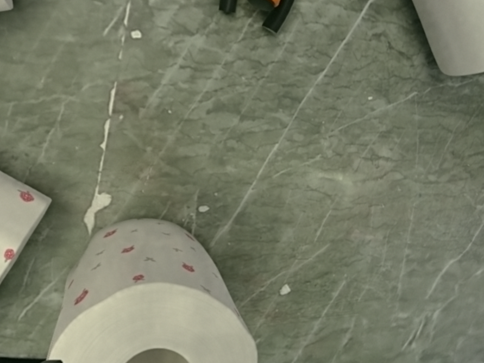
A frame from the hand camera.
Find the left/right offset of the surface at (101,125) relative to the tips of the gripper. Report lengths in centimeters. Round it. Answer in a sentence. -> The left/right gap between the gripper fingers and the surface at (101,125) measures 7 cm to the left.
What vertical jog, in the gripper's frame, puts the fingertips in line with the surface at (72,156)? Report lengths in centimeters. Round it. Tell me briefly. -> It's 4 cm down in the gripper's frame.
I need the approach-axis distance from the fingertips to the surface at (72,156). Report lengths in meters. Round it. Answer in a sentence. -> For the fingertips to be even with the surface at (72,156), the arm must advance 0.18 m.
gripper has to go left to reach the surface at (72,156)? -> yes
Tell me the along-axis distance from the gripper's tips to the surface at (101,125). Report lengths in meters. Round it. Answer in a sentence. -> Along the tool axis, the surface at (101,125) sits beyond the tool tip by 0.19 m.
